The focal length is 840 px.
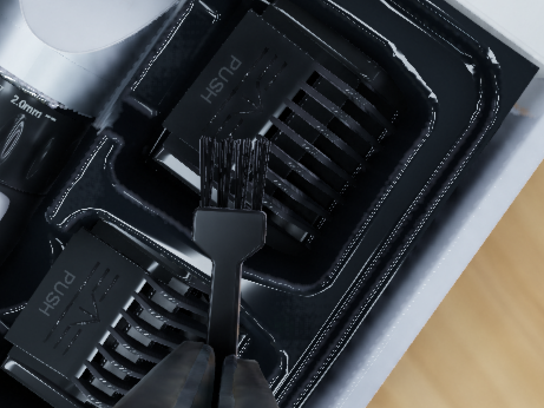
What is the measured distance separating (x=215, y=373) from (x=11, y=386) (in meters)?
0.074

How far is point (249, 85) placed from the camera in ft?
0.603

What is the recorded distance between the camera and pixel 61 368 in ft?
0.630

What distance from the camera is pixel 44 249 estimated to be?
0.650 ft

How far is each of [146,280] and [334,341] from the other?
0.145 feet

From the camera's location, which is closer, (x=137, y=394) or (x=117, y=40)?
(x=137, y=394)

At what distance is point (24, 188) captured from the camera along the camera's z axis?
0.618 ft

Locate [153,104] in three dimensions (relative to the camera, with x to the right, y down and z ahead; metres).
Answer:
(-0.027, -0.023, 0.190)

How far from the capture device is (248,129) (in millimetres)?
185

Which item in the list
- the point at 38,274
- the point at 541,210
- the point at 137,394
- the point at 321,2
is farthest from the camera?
the point at 541,210

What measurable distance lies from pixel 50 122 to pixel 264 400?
0.093m

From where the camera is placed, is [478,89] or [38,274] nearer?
[478,89]

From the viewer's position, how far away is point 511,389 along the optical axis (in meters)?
0.252

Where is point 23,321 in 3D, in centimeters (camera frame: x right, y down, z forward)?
(-5.7, 2.7, 19.0)

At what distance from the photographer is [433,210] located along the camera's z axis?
0.180 m

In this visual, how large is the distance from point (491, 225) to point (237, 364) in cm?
6.7

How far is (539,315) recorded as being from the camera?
248 millimetres

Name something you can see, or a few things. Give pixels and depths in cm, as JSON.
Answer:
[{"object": "guide comb", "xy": [295, 48], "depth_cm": 18.3}, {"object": "small black cleaning brush", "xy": [231, 231], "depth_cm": 14.7}]
